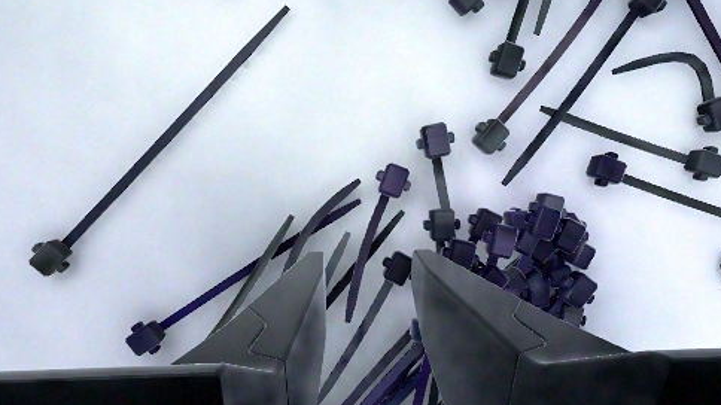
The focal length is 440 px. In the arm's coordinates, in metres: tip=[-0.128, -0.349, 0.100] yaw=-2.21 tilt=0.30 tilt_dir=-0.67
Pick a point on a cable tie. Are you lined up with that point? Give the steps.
Cable tie: pixel (43, 255)
Where the gripper would land: (360, 253)
Error right in the image ≈ -0.093 m
Error up in the image ≈ 0.002 m
Image right, in the arm's axes = (cos(yaw), sin(yaw)) = (cos(-2.21), sin(-2.21)) = (-0.597, -0.803)
Image up, in the arm's axes = (-sin(yaw), cos(yaw)) = (0.803, -0.597)
Move = error right × image right + error up × image up = -0.093 × (-0.597, -0.803) + 0.002 × (0.803, -0.597) = (0.057, 0.073) m
Target = tip + move = (-0.128, -0.349) + (0.057, 0.073) = (-0.071, -0.276) m
Length of the move = √(0.057² + 0.073²) = 0.093 m
Lined up (within 0.02 m)? 0.093 ≥ 0.02, so no
